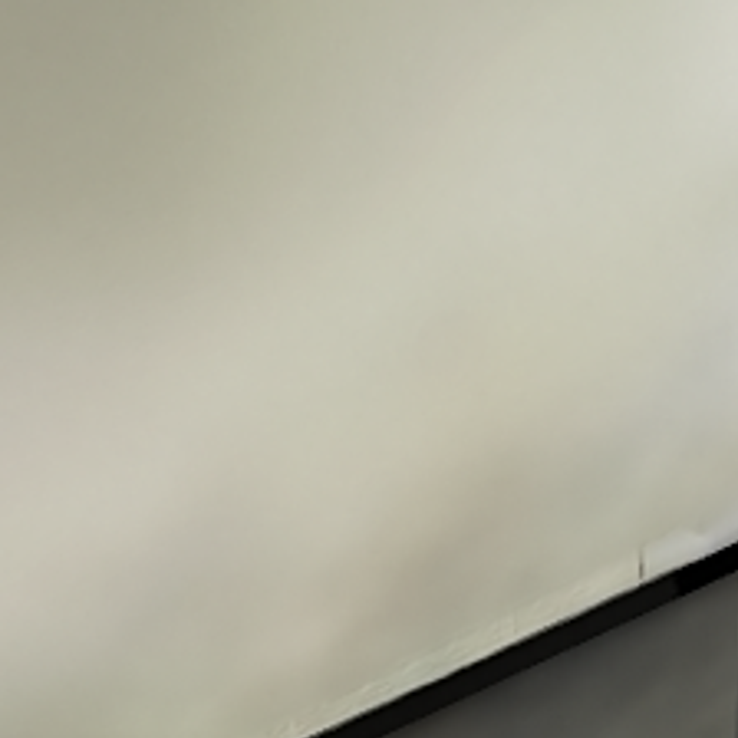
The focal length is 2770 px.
> I need to know: is the surface at (130, 31) over 19 feet from the camera?
no
> The surface at (202, 601) to the surface at (667, 472), how far? Report lengths in feet. Digits only.
2.4
> What's the distance to the surface at (667, 472) from the camera position? Report lengths in feet. Digits only.
13.0
